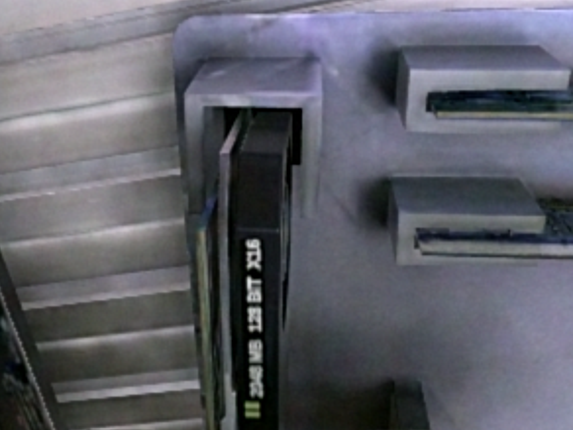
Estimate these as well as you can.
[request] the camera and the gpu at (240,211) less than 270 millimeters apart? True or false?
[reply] True.
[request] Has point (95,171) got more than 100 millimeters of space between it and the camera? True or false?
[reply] True.
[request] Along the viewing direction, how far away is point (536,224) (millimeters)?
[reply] 165 millimeters.
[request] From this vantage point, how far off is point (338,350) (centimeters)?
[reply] 21.5 centimeters.
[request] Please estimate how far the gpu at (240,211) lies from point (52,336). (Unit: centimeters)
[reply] 13.4 centimeters.
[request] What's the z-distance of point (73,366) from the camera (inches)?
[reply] 9.1 inches.
